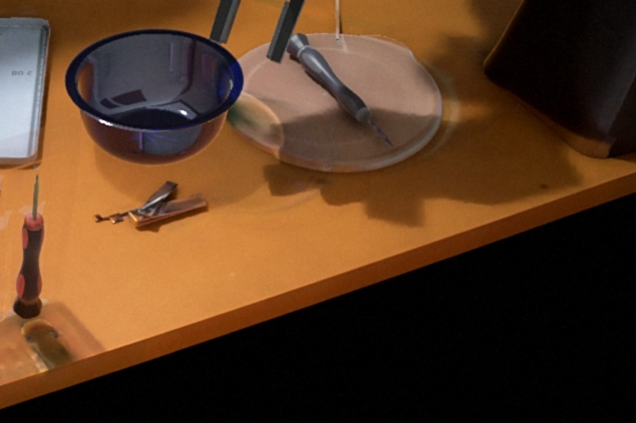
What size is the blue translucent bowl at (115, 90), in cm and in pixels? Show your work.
Actual size ~ 11.2 cm
Edge pixels: (70, 97), (238, 97)
Size in pixels = 238 - 70 = 168 px
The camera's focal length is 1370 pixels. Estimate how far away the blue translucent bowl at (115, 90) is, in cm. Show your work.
Depth = focal length * actual size / size in pixels = 1370 * 11.2 / 168 = 91.3 cm
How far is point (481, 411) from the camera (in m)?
1.07
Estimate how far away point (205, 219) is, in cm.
90.1
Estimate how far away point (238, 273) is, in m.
0.87
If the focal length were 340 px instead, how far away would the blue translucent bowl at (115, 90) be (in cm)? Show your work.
Depth = focal length * actual size / size in pixels = 340 * 11.2 / 168 = 22.7 cm
